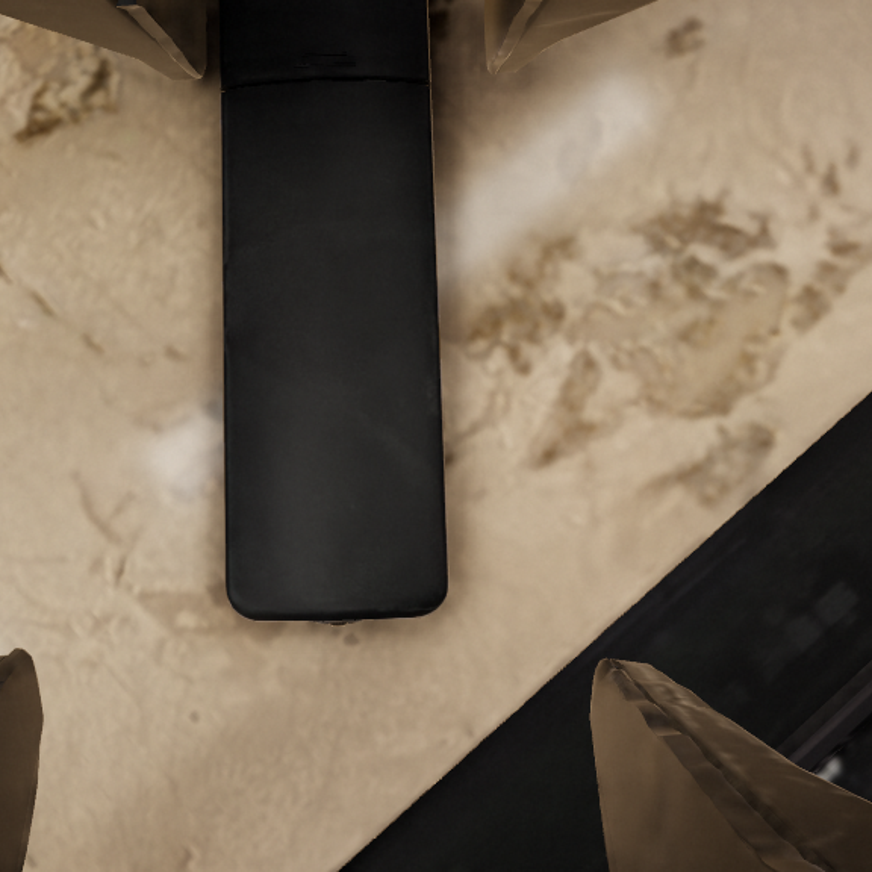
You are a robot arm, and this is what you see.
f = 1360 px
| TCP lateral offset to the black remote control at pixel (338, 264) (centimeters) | 0.5 right |
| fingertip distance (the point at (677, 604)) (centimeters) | 13.0 |
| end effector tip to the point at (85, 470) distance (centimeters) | 11.3 |
